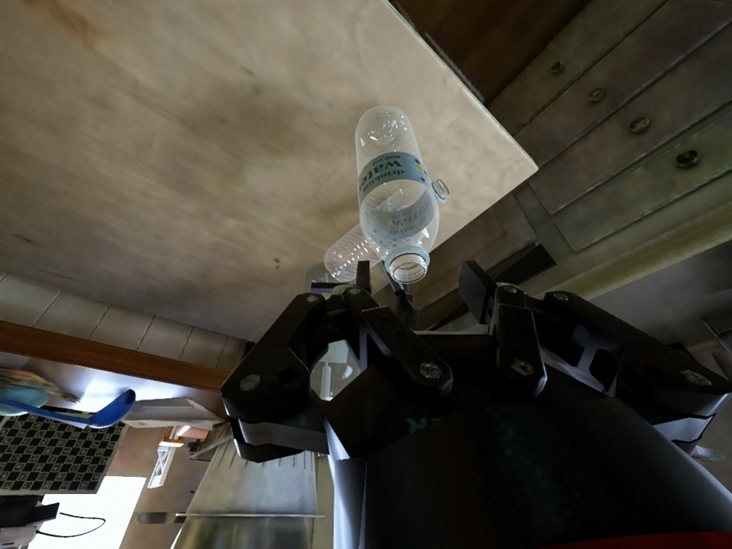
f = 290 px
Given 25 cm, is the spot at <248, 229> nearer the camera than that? no
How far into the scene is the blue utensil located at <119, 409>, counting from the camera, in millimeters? 437 mm
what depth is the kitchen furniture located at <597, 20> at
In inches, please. 31.9 in
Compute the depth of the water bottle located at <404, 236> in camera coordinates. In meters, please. 0.193 m
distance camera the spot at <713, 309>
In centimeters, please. 62.2 cm
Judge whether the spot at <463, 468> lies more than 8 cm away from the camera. no
